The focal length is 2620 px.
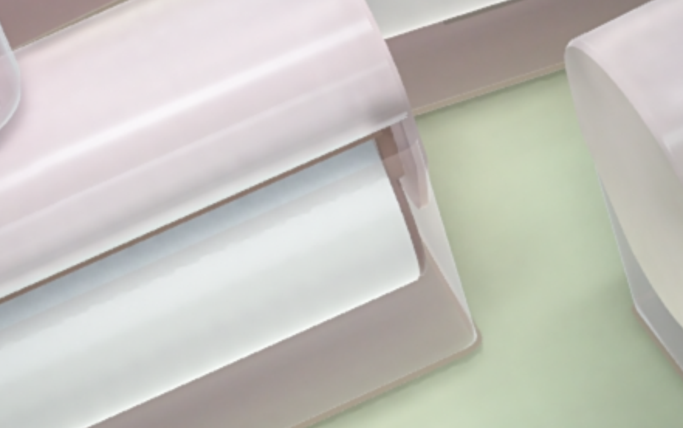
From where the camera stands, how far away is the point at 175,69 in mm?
350

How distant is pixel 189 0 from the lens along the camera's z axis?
1.175 ft

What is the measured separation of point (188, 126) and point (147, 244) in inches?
0.77

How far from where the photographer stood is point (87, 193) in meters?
0.346

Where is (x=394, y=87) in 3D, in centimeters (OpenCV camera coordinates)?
(0.7, -1.7, 35.0)

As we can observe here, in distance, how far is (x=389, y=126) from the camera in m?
0.354

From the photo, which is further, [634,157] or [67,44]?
[67,44]

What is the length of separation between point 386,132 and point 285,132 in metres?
0.015

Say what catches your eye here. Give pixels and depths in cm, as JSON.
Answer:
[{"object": "pink cylinder", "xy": [181, 281], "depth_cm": 35.4}]

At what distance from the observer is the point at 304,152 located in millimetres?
351

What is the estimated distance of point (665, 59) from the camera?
0.325 meters

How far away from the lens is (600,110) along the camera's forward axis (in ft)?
1.113

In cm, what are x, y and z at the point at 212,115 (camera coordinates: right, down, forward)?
(-1.7, -1.3, 34.7)

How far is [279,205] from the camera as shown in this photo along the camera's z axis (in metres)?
0.359

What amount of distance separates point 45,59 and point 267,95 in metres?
0.032

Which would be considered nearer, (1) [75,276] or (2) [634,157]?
(2) [634,157]
